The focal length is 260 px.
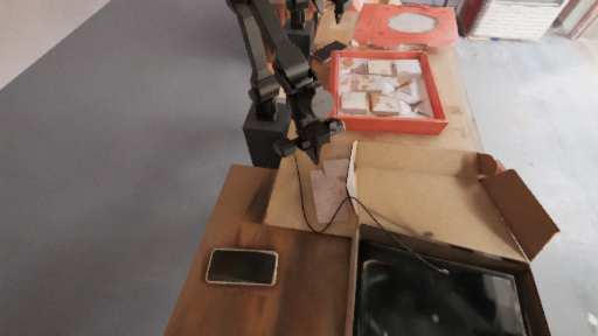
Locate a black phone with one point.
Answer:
(334, 46)

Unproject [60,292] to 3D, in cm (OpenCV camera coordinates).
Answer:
(-114.9, 59.9, 125.7)

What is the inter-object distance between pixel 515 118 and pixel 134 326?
102.89 inches

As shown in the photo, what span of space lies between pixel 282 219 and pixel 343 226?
16.1 centimetres

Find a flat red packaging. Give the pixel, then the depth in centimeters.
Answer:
(425, 27), 118.5 centimeters

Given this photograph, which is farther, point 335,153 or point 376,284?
point 335,153

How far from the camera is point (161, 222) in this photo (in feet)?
4.768

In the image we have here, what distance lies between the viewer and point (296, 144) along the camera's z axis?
2.177 feet

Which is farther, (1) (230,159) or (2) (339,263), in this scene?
(1) (230,159)

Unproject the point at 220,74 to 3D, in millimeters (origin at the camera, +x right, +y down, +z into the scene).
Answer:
(-662, -790, 2195)

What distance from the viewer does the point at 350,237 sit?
658mm

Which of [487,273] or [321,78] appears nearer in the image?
[487,273]

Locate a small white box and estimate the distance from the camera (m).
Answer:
(384, 68), 0.970 m

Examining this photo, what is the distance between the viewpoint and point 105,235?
1416 millimetres

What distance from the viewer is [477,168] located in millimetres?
748

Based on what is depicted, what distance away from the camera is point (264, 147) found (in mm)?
952

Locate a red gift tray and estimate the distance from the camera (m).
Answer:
(426, 106), 0.862 m

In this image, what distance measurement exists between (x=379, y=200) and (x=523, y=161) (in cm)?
159.0

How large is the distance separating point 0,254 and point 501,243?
2.170 metres

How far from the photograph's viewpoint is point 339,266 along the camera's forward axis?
61.8cm

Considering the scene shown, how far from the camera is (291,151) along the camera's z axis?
2.082 ft
